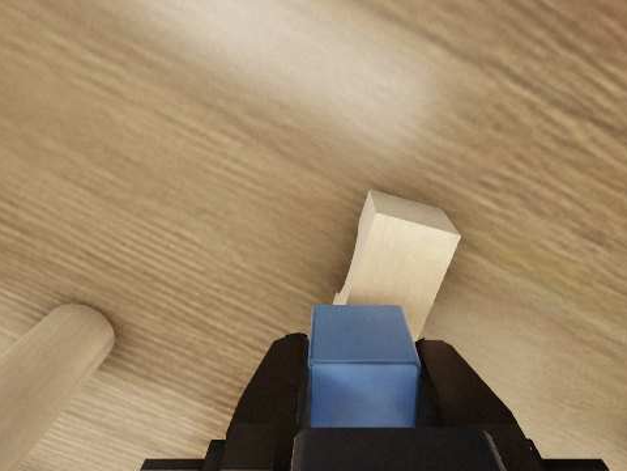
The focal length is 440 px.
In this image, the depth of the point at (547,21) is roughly 14.6cm.
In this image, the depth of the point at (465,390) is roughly 10.4cm.
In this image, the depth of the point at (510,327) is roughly 18.9cm.
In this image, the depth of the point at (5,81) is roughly 16.3cm.
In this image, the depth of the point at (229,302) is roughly 19.1cm.
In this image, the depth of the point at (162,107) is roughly 16.3cm.
